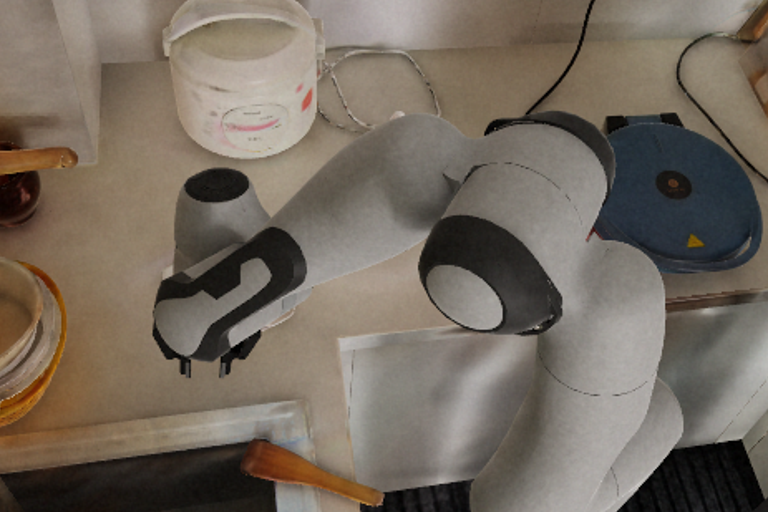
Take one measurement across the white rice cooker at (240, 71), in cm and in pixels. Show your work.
True size ≈ 23.8 cm
Edge pixels: (171, 71), (321, 71)
Size in pixels = 321 − 171 = 150 px
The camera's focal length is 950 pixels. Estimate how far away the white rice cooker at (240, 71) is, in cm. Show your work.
Depth = focal length × true size / size in pixels = 950 × 23.8 / 150 = 150.7 cm
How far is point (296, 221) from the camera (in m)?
0.85
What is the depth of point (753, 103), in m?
1.84
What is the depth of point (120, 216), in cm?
149.4
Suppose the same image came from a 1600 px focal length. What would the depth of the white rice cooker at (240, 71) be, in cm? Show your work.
Depth = focal length × true size / size in pixels = 1600 × 23.8 / 150 = 253.9 cm
